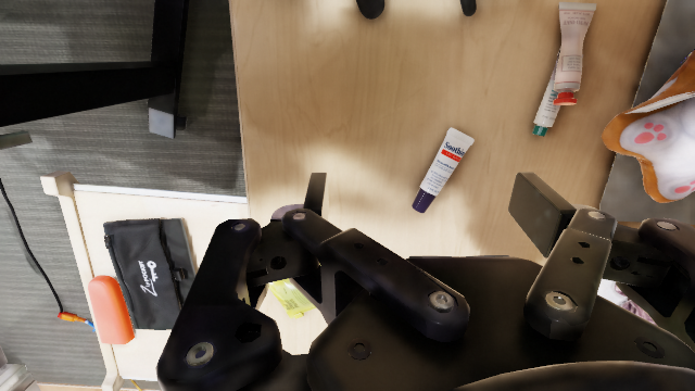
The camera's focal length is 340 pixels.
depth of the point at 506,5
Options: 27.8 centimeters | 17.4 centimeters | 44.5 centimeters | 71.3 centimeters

27.8 centimeters

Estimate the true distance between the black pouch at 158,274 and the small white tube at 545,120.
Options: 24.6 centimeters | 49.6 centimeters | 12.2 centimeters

49.6 centimeters

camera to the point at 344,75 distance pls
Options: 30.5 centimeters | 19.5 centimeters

30.5 centimeters

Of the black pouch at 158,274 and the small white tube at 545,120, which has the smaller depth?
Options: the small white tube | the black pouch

the small white tube

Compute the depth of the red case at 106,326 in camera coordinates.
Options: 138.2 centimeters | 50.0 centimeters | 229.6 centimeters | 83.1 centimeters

50.0 centimeters

